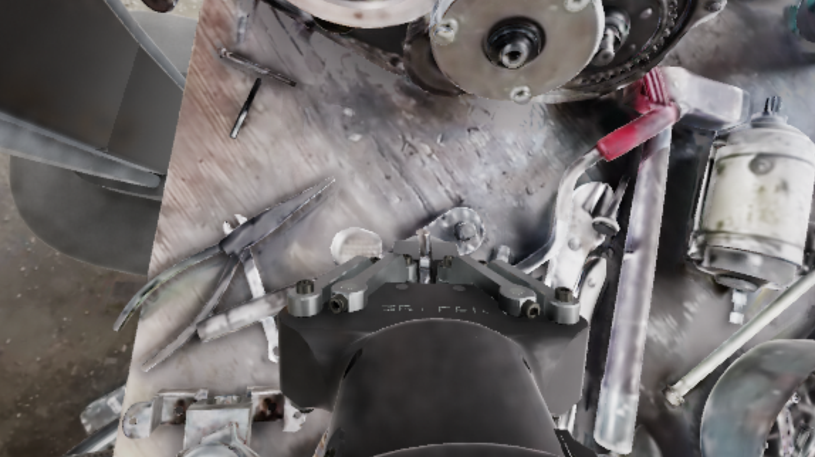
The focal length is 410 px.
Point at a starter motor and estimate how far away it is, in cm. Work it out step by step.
Location: (744, 180)
Opposite edges: (714, 136), (792, 283)
Size in pixels = sqrt((792 - 714)^2 + (283 - 136)^2) = 166 px
Physical size: about 12.8 cm
Depth = focal length * physical size / size in pixels = 410 * 12.8 / 166 = 31.6 cm
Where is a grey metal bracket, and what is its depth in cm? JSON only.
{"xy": [149, 413], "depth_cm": 28.1}
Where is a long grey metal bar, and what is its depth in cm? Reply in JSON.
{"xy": [619, 355], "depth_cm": 32.6}
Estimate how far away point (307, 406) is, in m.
0.11
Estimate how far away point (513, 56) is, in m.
0.17
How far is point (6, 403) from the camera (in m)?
0.97
